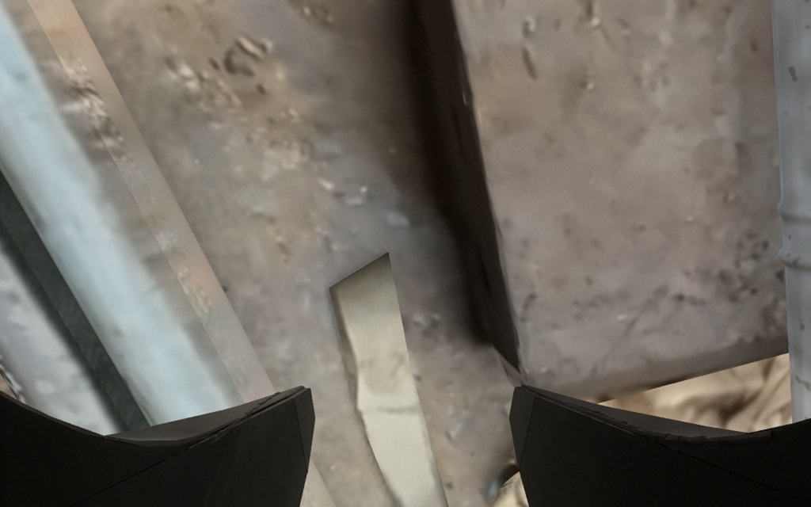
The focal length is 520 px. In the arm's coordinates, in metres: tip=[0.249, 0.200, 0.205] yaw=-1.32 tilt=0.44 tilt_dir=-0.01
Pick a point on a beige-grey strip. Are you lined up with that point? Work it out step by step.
Beige-grey strip: pixel (387, 402)
Spot straight below the gripper: (377, 281)
Gap right in the picture ≈ 0.005 m
Gap up in the picture ≈ -0.058 m
Picture right, in the arm's axes = (cos(yaw), sin(yaw)) = (cos(-1.32), sin(-1.32)) = (0.248, -0.969)
Picture up, in the arm's axes = (-sin(yaw), cos(yaw)) = (0.969, 0.248)
Move = gap right × picture right + gap up × picture up = 0.005 × (0.248, -0.969) + (-0.058) × (0.969, 0.248) = (-0.055, -0.019) m
New position = tip + move = (0.249, 0.200) + (-0.055, -0.019) = (0.194, 0.181) m
Length of the move = √((-0.055)² + (-0.019)²) = 0.058 m
Lined up (within 0.02 m)? 0.058 ≥ 0.02, so no
